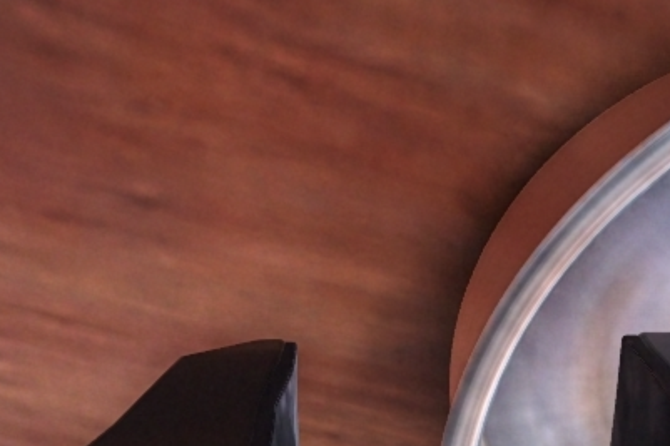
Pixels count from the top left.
(1) sideways + vertical offset from gripper axis to the point at (268, 167)
Solution: 0.9 inches left, 0.9 inches up.
(2) How much more forward travel do the fingers need to be level with the point at (204, 338)?
Solution: Roughly 0.8 inches.
(3) Advance the TCP 1.5 inches along its approach direction: would it remain short of the point at (268, 167)? Answer yes or no.
Solution: No.
(4) Does aligning the hand with the point at (204, 338) involve moving right? Answer yes or no.
Solution: No.
